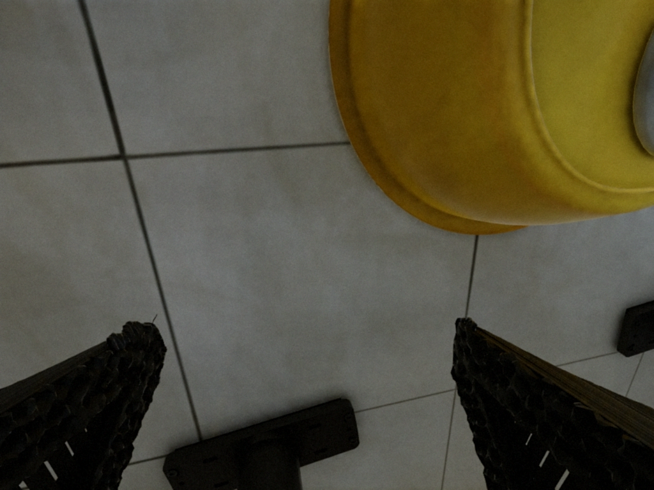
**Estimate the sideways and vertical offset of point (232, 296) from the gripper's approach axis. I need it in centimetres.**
Aligning the claw with point (232, 296) in the gripper's own frame takes 7.4cm left and 9.9cm down.

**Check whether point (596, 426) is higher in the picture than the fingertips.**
No.

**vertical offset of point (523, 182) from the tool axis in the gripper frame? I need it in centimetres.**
In the gripper's frame, the vertical correction needed to align with point (523, 182) is 2.1cm up.

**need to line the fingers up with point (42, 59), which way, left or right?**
Point (42, 59) is positioned to the gripper's left.

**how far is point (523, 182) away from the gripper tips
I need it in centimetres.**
From the end effector fingertips to point (523, 182) it is 15.7cm.

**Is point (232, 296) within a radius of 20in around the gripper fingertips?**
Yes.

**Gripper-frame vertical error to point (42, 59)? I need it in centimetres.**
In the gripper's own frame, the vertical correction needed to align with point (42, 59) is 8.5cm up.

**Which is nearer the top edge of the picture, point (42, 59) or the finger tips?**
Point (42, 59) is closer to the top edge than the finger tips.

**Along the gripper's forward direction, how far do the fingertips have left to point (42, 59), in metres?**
The along-axis distance from the fingertips to point (42, 59) works out to 0.160m.

